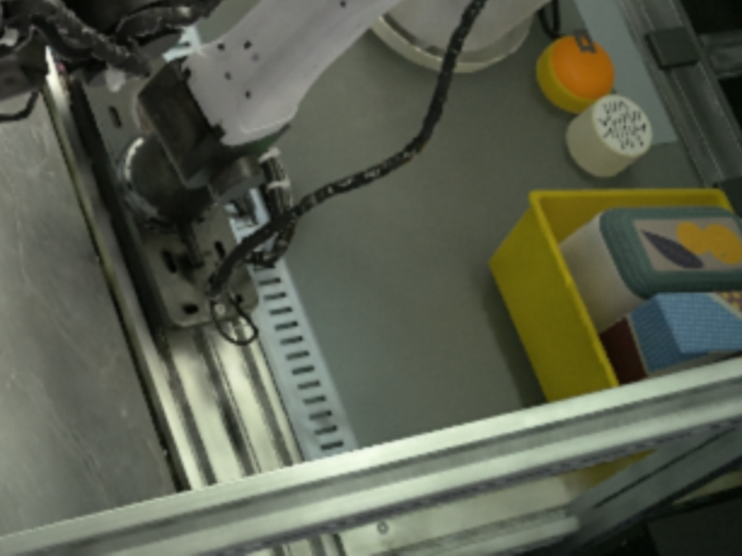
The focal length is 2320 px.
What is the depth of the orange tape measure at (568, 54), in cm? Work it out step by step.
Real size: about 5.1 cm
Edge pixels: (539, 81), (589, 37)
Size in pixels = sqrt((589 - 539)^2 + (81 - 37)^2) = 67 px
Depth = focal length * real size / size in pixels = 2320 * 5.1 / 67 = 176.6 cm
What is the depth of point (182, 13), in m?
1.08
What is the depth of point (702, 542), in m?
1.63
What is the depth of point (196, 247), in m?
1.54
